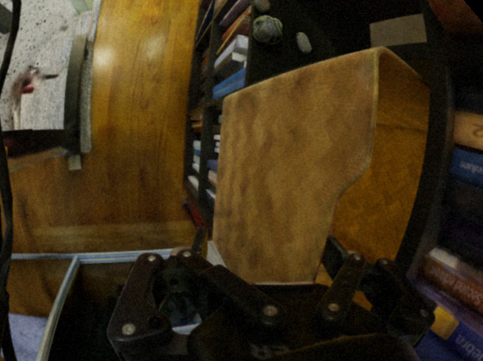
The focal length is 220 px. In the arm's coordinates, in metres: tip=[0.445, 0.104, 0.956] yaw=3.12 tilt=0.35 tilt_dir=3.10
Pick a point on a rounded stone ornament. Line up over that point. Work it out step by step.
Rounded stone ornament: pixel (267, 26)
Spot straight below the gripper: (168, 146)
Error right in the picture: about 0.112 m
Error up in the picture: about 0.295 m
Picture right, in the arm's axes = (cos(yaw), sin(yaw)) = (cos(3.12), sin(3.12)) = (-1.000, 0.022)
Picture up, in the arm's axes = (-sin(yaw), cos(yaw)) = (-0.022, -1.000)
Move = error right * picture right + error up * picture up = 0.112 * (-1.000, 0.022) + 0.295 * (-0.022, -1.000) = (-0.118, -0.293) m
Goal = tip + move = (0.445, 0.104) + (-0.118, -0.293) = (0.327, -0.189) m
Distance to move = sqrt((-0.118)^2 + (-0.293)^2) = 0.316 m
Already lined up (within 0.02 m)? 0.316 >= 0.02, so no
